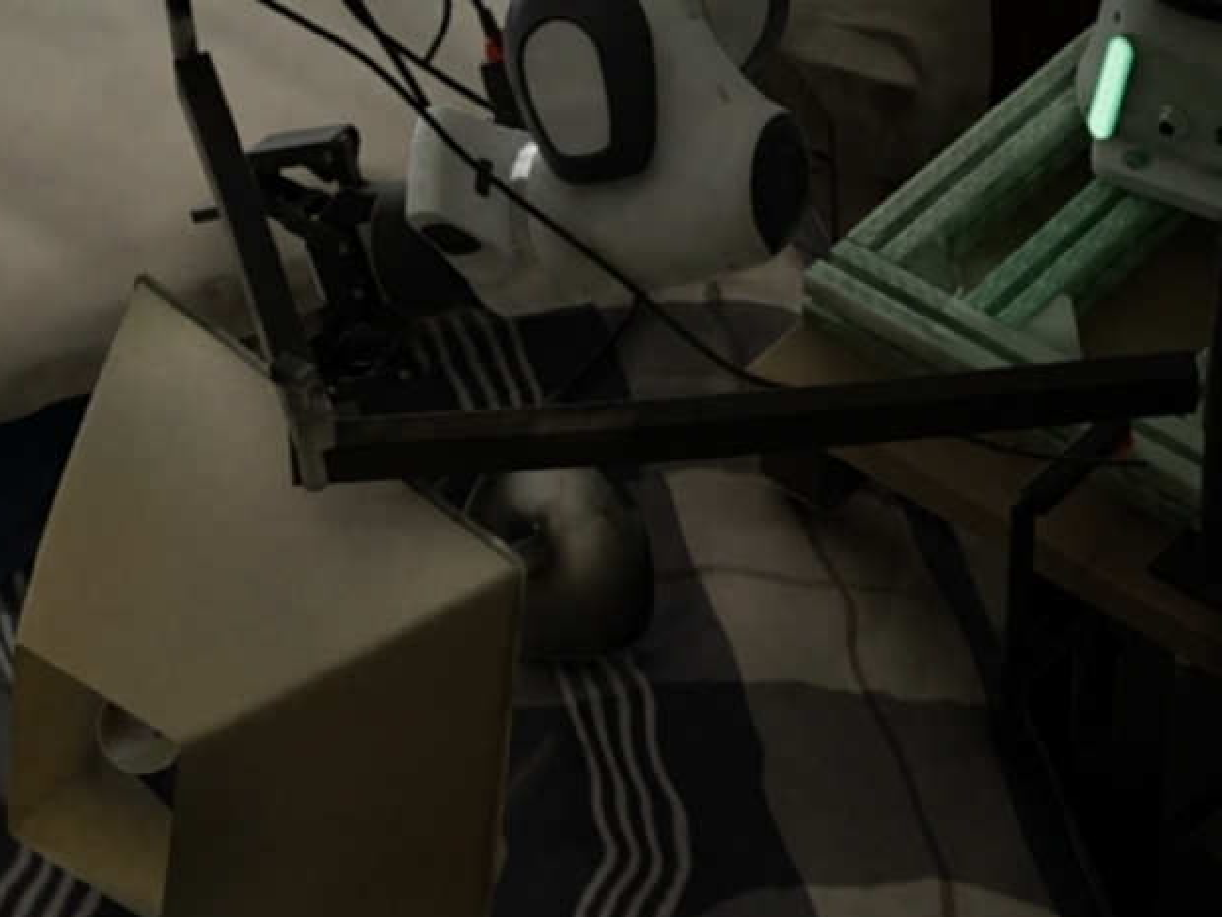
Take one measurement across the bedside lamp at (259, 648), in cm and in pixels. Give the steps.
Actual size ≈ 24.8 cm
Opposite edges: (37, 557), (508, 751)
Size in pixels = √((508 − 37)² + (751 − 557)²) = 509 px
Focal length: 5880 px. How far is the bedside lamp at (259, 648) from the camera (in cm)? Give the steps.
Depth = focal length × actual size / size in pixels = 5880 × 24.8 / 509 = 286.5 cm
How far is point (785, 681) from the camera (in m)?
3.15
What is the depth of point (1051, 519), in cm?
310.9
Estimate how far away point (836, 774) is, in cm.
311.4
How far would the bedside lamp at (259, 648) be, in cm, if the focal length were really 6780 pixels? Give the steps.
Depth = focal length × actual size / size in pixels = 6780 × 24.8 / 509 = 330.3 cm
